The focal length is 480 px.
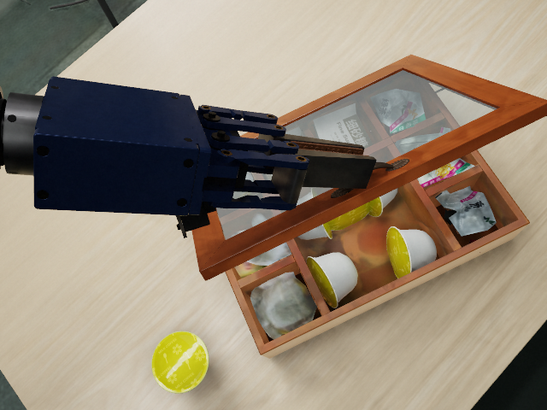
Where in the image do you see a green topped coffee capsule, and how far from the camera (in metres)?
[170,356], 0.439 metres

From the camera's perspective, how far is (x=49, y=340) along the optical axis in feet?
1.64

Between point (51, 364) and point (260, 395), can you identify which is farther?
point (51, 364)

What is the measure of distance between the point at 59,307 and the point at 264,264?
23.1cm

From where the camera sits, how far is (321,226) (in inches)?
18.08

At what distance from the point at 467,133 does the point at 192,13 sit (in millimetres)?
431

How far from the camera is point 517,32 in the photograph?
54.9 cm

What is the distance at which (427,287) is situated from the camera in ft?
1.52

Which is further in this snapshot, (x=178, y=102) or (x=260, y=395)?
(x=260, y=395)

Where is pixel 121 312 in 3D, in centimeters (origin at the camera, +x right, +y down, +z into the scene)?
(-15.6, 11.0, 49.9)

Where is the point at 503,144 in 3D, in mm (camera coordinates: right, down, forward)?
(240, -63, 504)

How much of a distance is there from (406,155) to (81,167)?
0.21 metres

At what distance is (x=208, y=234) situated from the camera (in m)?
0.35

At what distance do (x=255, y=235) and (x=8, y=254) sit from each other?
1.174 ft

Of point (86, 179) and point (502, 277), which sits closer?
point (86, 179)

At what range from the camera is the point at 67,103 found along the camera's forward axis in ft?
0.82

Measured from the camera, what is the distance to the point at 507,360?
0.43 metres

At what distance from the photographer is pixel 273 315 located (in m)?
0.44
